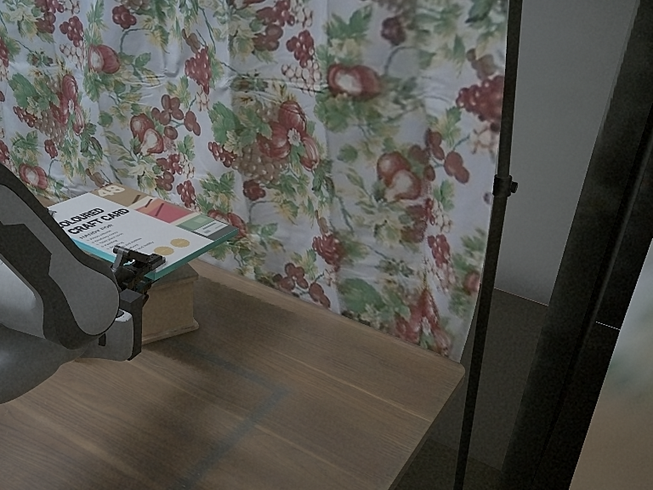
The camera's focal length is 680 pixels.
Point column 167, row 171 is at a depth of 1.45 metres.
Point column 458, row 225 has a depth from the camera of 1.10 metres.
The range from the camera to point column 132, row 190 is 1.27 metres.
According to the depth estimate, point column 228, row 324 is 1.25 metres from the camera.
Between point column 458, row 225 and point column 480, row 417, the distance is 1.51 metres.
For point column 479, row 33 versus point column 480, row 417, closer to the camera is point column 479, row 33.
